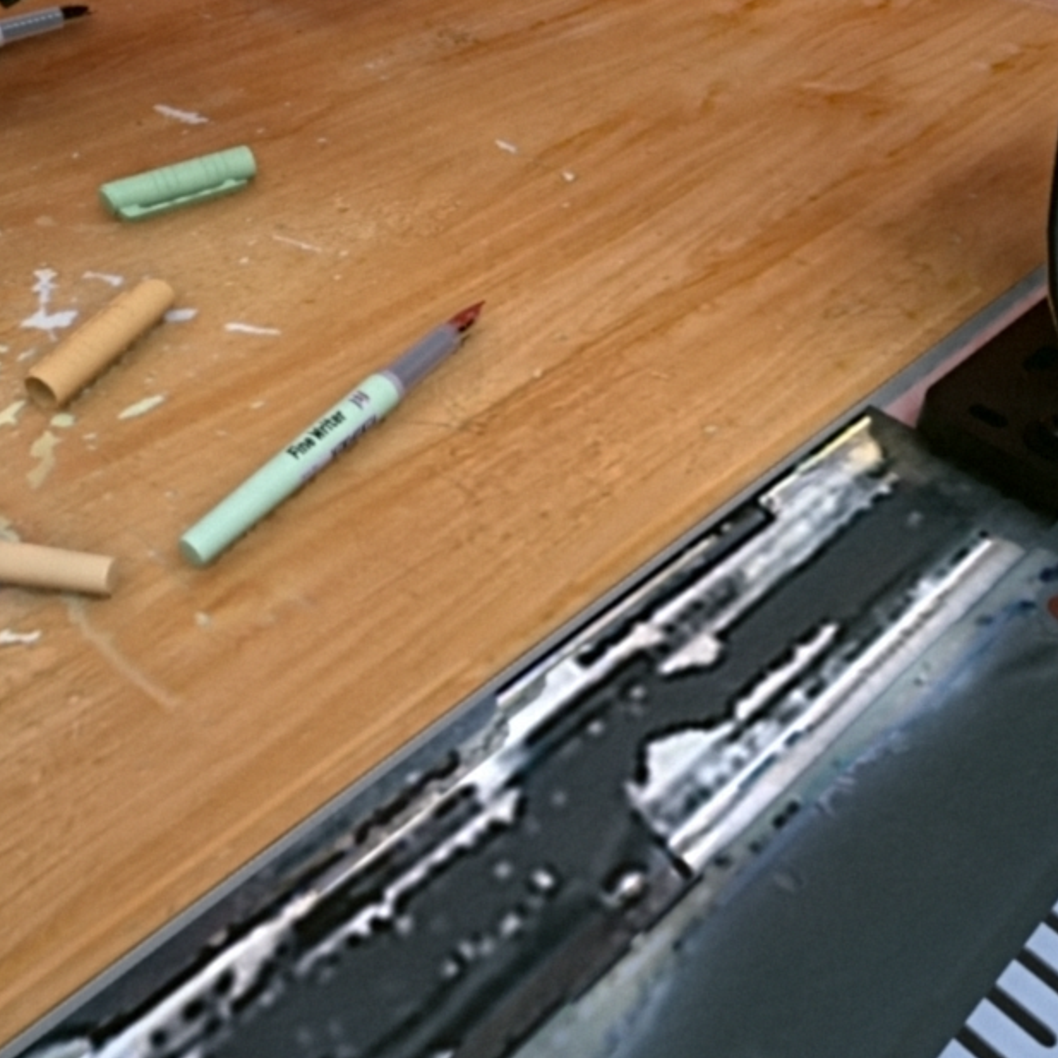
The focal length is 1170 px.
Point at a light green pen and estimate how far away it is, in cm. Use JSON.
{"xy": [244, 515], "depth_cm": 30.1}
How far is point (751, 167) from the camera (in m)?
0.448
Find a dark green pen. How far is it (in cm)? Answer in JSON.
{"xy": [14, 30], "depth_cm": 54.2}
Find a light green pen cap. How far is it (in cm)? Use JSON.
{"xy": [119, 203], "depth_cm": 42.1}
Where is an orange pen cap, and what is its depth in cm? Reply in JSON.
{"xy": [112, 340], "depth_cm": 35.6}
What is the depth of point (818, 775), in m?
0.250
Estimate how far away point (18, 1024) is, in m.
0.215
